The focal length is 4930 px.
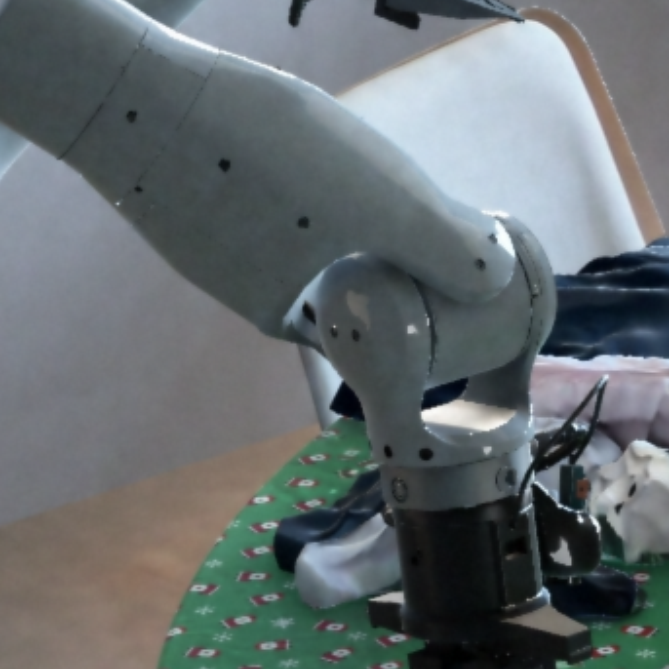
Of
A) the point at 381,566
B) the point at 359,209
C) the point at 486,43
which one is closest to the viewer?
the point at 359,209

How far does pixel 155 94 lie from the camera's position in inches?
91.74

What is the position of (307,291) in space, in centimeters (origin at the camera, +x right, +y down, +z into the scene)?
(-1.3, -2.1, 241.4)

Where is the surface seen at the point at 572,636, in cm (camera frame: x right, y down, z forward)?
(11.4, 14.5, 237.0)

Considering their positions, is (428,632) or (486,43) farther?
(486,43)

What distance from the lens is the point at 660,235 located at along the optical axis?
12.239 feet

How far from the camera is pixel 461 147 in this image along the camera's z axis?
3.592 metres

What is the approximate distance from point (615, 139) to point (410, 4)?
1.911 ft

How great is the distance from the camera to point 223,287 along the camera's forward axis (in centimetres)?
237.9

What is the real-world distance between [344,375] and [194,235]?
101 mm

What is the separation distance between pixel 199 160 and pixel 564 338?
90.2cm

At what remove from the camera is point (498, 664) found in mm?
2408

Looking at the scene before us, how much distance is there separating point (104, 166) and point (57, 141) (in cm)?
2.5

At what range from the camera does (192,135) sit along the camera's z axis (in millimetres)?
2328

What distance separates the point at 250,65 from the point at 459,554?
25.8 centimetres

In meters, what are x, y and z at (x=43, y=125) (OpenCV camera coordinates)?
(-0.138, -0.099, 2.340)

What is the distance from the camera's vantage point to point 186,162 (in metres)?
2.331

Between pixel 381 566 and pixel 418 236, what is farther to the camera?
pixel 381 566

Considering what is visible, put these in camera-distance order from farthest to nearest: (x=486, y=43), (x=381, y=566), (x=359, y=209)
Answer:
1. (x=486, y=43)
2. (x=381, y=566)
3. (x=359, y=209)

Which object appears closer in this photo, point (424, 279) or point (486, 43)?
point (424, 279)

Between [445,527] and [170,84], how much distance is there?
255 mm

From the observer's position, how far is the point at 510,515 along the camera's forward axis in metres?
2.393

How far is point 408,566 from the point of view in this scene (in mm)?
2408
